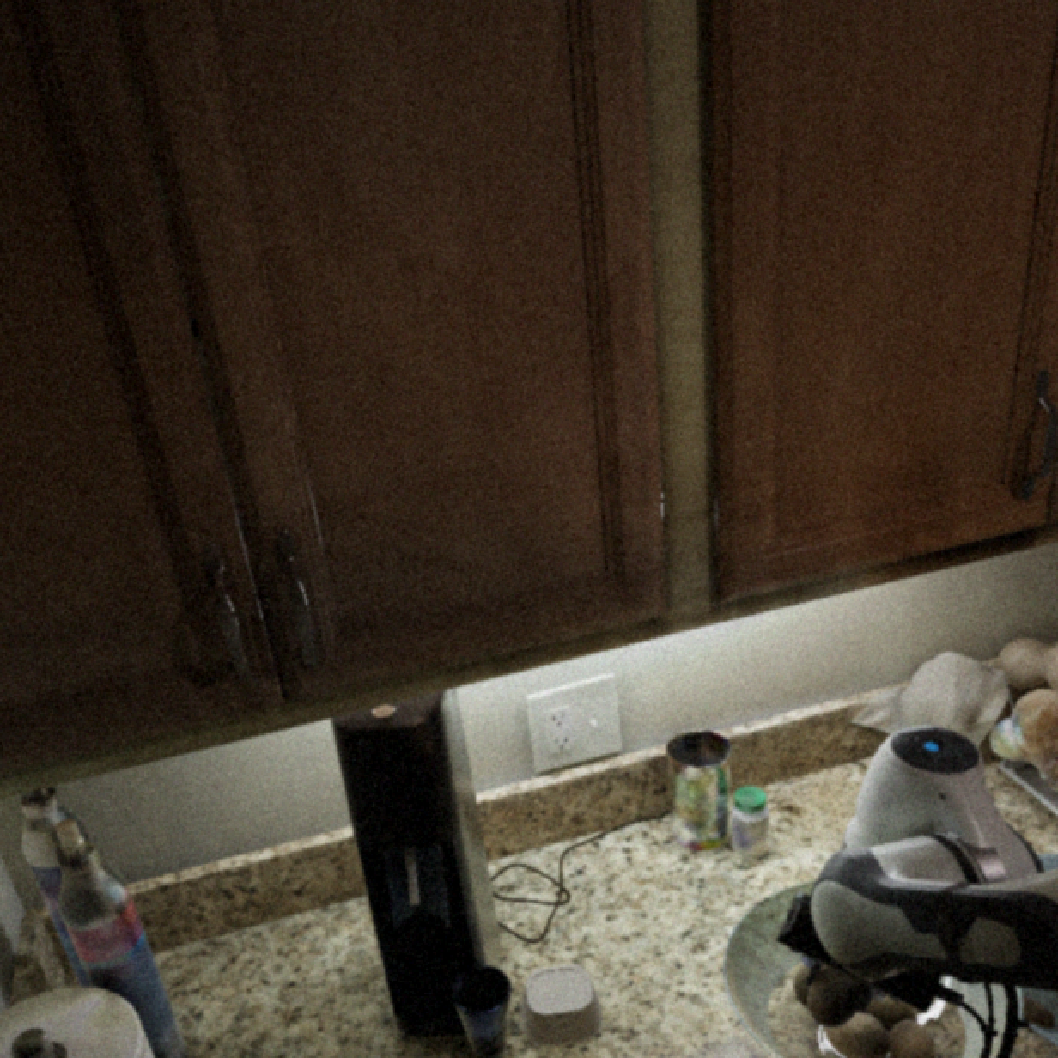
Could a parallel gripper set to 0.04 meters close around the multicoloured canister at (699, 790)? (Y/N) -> N
